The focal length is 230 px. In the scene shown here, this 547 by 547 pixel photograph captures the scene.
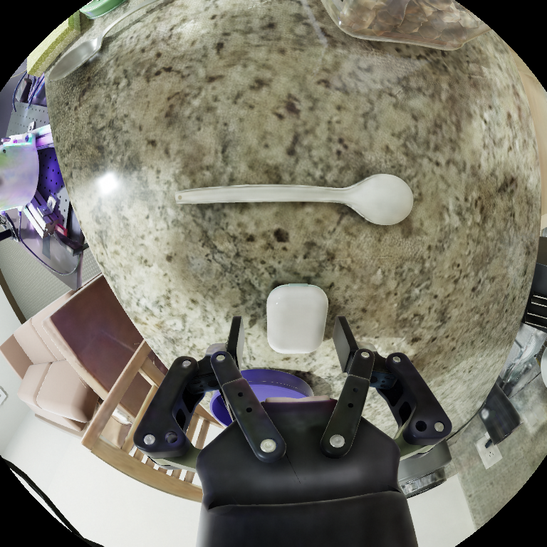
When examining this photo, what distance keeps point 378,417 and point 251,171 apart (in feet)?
1.131

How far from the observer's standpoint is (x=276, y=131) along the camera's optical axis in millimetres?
125

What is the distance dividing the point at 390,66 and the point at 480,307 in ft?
0.834

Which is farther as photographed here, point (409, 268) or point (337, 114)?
point (409, 268)

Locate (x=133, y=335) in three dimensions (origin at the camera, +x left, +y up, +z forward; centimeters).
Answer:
(76.4, -34.0, 104.0)

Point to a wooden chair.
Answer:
(100, 448)

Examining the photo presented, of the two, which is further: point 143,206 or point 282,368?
point 282,368

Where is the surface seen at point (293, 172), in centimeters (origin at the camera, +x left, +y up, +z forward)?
(-1.3, 6.6, 13.6)

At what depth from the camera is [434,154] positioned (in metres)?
0.123

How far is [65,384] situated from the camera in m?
0.763

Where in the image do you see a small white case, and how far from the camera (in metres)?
[287, 303], 0.151 metres

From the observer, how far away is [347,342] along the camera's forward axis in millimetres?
127

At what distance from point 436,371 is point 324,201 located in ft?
0.860

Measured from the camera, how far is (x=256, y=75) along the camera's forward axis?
10.7 centimetres

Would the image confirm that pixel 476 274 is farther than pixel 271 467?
Yes

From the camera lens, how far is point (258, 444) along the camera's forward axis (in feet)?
0.215

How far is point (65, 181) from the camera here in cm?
13.1

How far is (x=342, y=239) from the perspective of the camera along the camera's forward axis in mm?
154

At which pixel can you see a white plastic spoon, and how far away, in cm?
[390, 190], 12.5 cm

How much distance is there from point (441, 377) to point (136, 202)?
0.394 m
